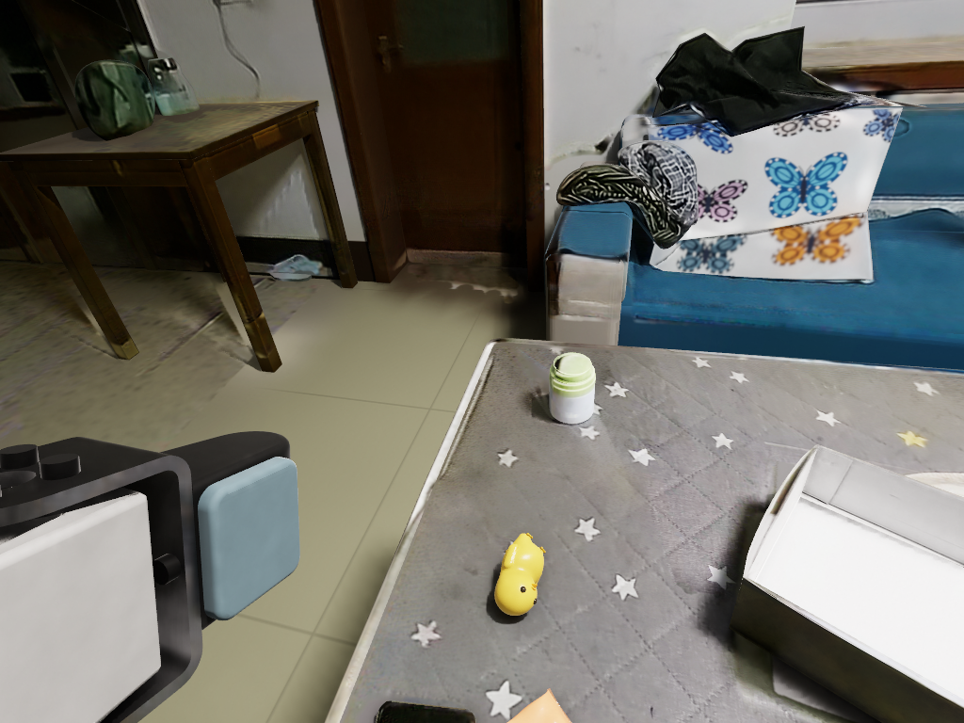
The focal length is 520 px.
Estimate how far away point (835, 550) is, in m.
0.488
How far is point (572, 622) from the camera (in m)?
0.456
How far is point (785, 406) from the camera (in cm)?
65.2
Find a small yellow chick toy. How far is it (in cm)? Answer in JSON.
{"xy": [514, 594], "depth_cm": 44.6}
